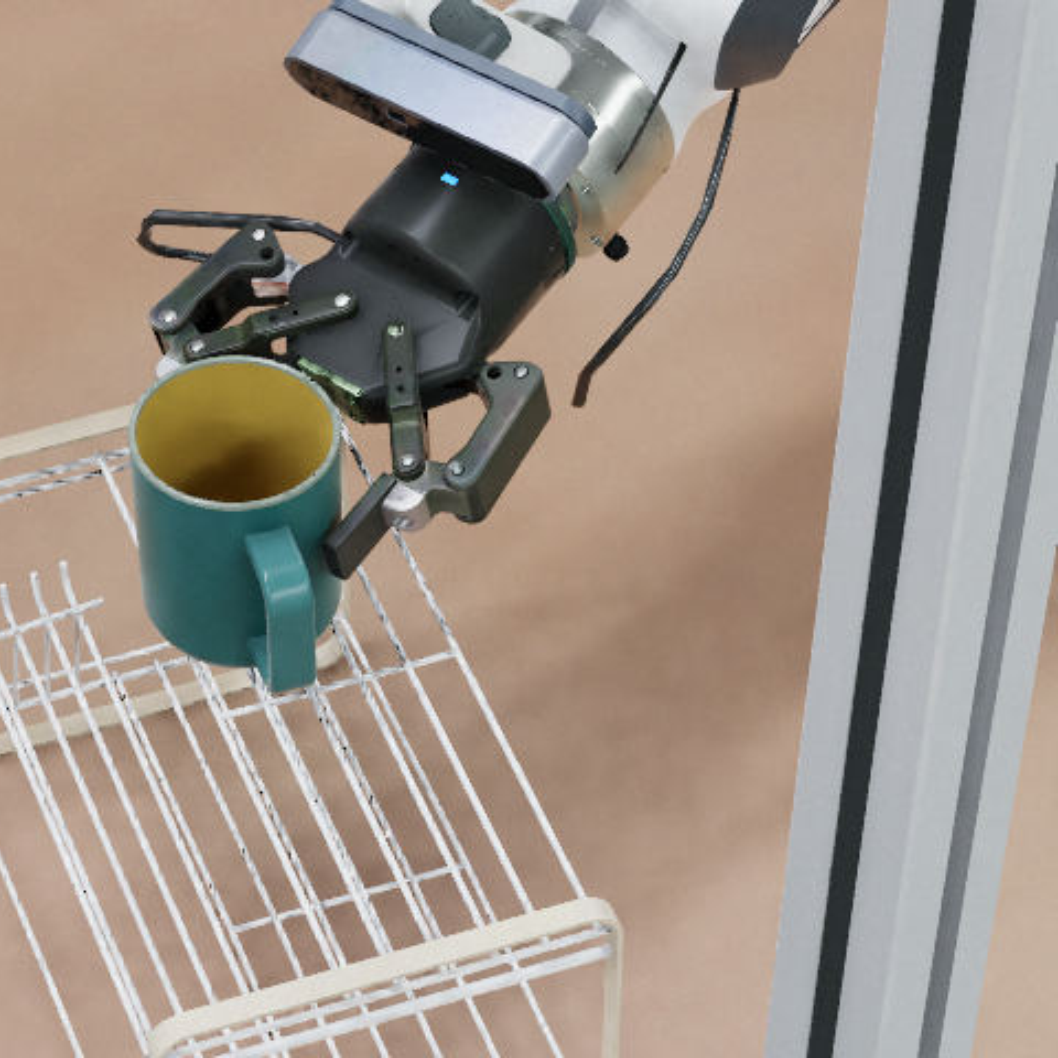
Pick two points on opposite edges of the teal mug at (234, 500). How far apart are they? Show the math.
Actual size: about 11.6 cm
Edges: (234, 355), (234, 667)
Size in pixels = 667 - 355 = 312 px
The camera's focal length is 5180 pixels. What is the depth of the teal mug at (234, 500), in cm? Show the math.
Distance = focal length * actual size / size in pixels = 5180 * 11.6 / 312 = 192.6 cm
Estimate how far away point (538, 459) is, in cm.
223.2
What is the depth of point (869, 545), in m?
1.22
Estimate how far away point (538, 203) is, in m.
1.94
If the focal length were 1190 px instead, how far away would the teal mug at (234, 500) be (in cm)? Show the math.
Distance = focal length * actual size / size in pixels = 1190 * 11.6 / 312 = 44.2 cm
